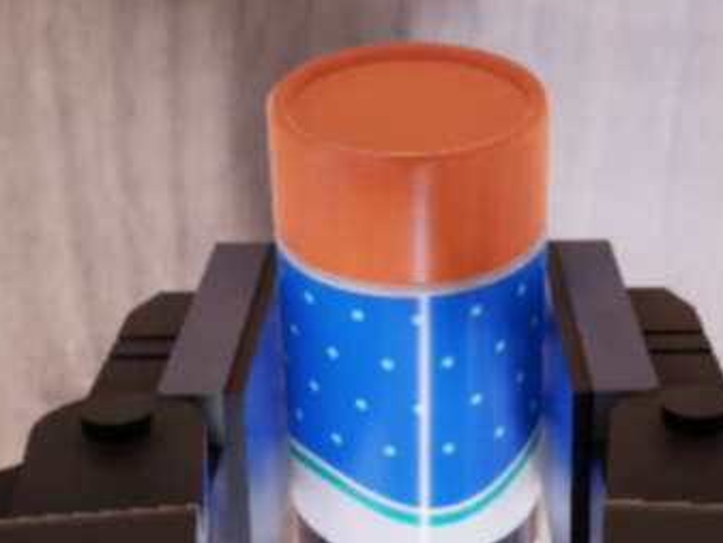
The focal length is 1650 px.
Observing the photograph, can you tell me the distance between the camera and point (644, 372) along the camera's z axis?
0.12 meters

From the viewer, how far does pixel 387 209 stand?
13.2 centimetres

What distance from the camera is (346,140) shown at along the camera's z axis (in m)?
0.14

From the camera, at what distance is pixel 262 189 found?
0.730 ft

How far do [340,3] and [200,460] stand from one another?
0.11 meters

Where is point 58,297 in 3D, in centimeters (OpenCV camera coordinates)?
(-4.1, 0.3, 23.1)

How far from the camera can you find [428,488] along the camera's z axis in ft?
0.48

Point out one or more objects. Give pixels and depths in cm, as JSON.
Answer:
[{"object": "glue stick", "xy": [428, 520], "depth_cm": 14.8}]

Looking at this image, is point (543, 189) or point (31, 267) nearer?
point (543, 189)

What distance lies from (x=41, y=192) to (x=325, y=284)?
0.09 metres

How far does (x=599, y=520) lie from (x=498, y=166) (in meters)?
0.03

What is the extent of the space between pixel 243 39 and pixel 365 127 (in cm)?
7.8

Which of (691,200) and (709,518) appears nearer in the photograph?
(709,518)

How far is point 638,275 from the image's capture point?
228 mm

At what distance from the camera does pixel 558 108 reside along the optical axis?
21.6 centimetres

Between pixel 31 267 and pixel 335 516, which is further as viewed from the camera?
pixel 31 267

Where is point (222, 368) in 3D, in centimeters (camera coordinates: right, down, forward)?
(-1.1, 0.7, 12.9)

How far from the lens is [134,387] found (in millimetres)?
135
